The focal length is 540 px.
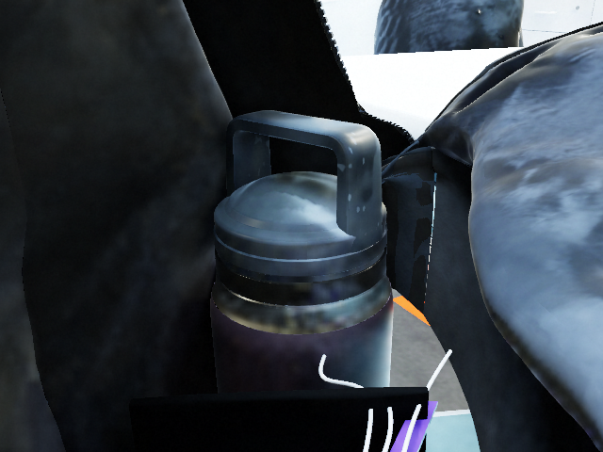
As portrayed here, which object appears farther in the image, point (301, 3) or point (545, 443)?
point (301, 3)

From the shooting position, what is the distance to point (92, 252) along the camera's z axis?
18.0 cm

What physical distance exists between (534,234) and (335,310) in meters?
0.106

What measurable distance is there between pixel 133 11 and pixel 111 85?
0.034 m

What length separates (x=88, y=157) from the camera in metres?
0.166

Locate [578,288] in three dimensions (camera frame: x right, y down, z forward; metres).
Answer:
(0.057, 0.013, 0.110)

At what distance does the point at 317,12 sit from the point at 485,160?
0.373ft

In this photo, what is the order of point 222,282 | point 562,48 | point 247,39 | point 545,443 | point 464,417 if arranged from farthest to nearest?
point 464,417 → point 247,39 → point 222,282 → point 562,48 → point 545,443

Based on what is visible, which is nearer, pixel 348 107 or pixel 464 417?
pixel 348 107

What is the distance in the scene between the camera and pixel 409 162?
261 mm

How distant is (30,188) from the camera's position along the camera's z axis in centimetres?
14.6

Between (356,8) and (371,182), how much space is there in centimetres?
105.9

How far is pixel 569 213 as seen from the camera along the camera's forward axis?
0.129 m

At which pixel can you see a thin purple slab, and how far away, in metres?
(412, 432), 0.187 metres

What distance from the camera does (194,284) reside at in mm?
277

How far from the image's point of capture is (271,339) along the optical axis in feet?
0.721

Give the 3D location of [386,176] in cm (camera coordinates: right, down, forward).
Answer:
(4.2, -2.4, 26.8)

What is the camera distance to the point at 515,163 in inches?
6.41
